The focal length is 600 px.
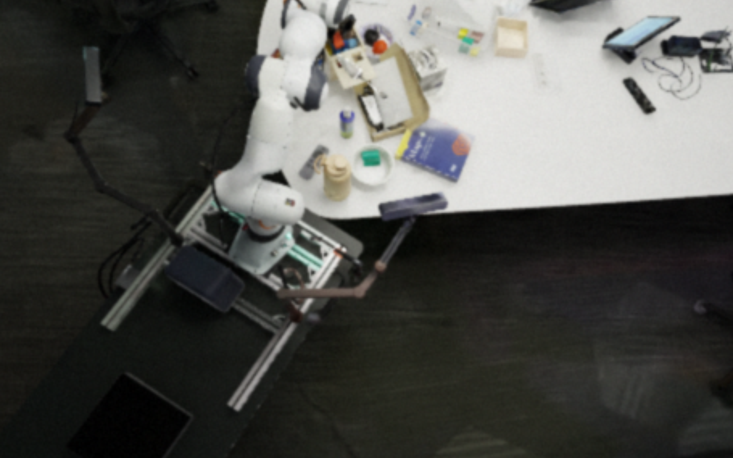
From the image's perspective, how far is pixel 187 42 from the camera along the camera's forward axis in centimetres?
312.7

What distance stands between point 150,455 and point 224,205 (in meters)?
0.77

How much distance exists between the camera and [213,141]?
9.811ft

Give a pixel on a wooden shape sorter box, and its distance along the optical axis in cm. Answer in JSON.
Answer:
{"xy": [337, 70], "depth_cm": 211.1}

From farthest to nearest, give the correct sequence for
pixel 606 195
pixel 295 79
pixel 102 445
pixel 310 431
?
pixel 310 431
pixel 606 195
pixel 102 445
pixel 295 79

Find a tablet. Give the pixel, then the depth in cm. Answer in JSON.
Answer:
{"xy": [622, 39], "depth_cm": 222.5}

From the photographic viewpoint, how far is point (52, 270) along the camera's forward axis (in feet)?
9.17

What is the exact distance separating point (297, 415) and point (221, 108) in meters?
1.50

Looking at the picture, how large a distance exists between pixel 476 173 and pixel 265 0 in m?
1.71

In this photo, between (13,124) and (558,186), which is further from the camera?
(13,124)

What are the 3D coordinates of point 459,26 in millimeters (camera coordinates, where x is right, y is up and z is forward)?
(357, 771, 2274)

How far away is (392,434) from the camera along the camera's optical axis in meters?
2.65

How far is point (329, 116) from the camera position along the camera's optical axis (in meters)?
2.21

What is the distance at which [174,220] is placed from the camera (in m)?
2.07

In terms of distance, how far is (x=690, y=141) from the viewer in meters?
2.25

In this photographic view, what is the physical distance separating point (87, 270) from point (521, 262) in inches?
78.17

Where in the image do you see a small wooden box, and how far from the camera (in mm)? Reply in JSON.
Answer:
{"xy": [517, 36], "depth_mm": 2330}

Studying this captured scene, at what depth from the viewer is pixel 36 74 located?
3.04 meters

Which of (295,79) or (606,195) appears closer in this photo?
(295,79)

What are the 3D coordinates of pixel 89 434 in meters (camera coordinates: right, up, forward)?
(-0.798, -0.596, 1.831)
